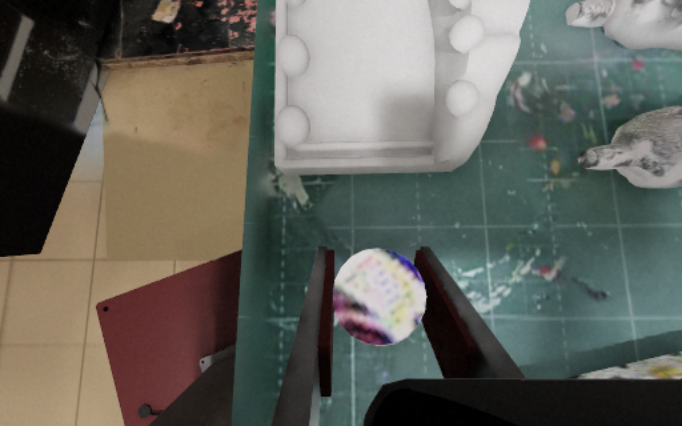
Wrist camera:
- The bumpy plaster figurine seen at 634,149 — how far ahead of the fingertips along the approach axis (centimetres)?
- 4.5 centimetres
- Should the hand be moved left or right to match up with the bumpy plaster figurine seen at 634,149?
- right
